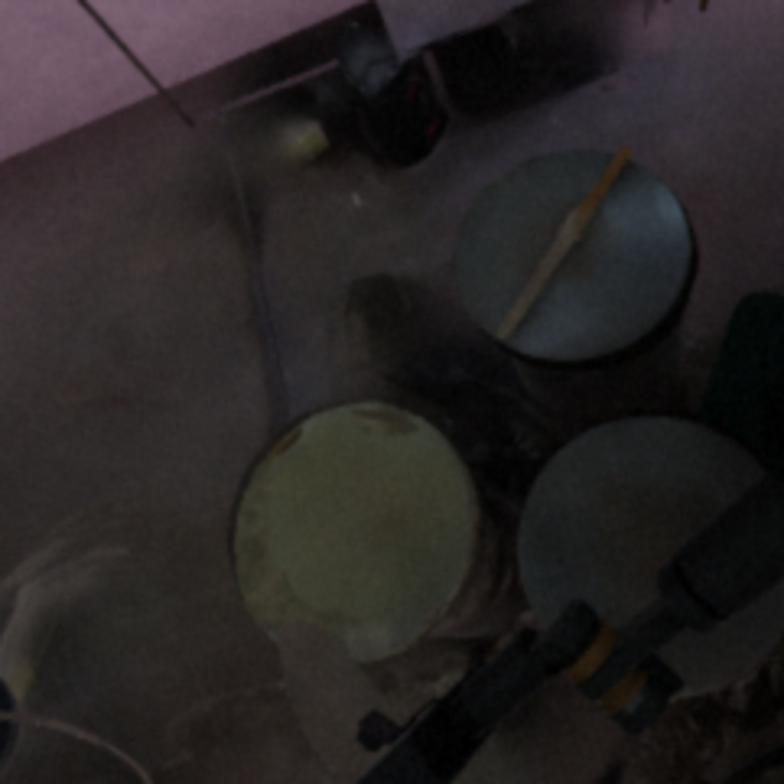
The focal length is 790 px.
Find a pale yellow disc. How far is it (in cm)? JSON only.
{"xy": [349, 483], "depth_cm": 130.0}
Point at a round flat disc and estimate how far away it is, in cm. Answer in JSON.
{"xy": [590, 317], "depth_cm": 129.9}
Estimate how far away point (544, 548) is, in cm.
118.6
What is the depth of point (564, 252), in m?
1.338
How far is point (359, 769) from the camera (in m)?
0.830
